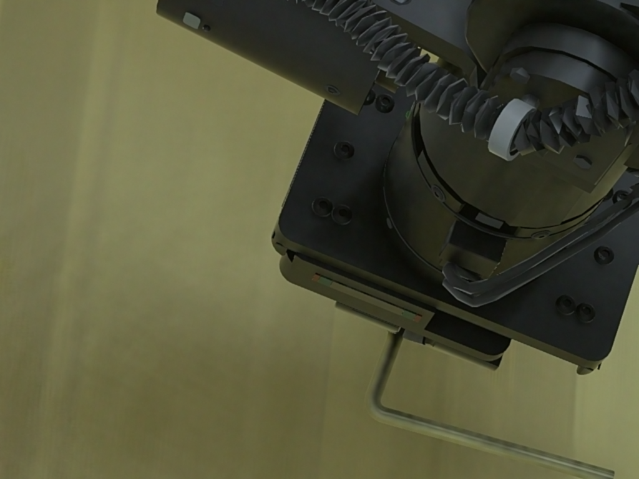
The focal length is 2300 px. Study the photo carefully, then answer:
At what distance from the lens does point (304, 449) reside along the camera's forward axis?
0.815m

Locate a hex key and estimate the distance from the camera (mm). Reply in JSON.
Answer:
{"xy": [422, 424], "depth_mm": 737}

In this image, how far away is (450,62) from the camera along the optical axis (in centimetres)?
55.9

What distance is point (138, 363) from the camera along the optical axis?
0.814 metres

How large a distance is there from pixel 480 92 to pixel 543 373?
1.182 feet

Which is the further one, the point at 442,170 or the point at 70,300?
the point at 70,300

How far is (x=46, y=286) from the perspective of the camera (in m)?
0.817

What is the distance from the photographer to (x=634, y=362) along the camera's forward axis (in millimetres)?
851

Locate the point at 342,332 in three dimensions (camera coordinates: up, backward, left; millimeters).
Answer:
(-34, -833, -8)

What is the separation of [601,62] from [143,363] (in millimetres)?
357

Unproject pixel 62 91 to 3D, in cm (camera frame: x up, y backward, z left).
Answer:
(5.4, -84.4, 9.5)

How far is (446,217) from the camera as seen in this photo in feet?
2.013

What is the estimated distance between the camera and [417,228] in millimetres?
632

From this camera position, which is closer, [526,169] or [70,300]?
[526,169]

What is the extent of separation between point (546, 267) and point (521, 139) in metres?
0.100

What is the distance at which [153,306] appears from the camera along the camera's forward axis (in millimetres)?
822

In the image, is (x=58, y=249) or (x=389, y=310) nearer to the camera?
(x=389, y=310)

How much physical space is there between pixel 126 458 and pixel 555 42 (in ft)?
1.155
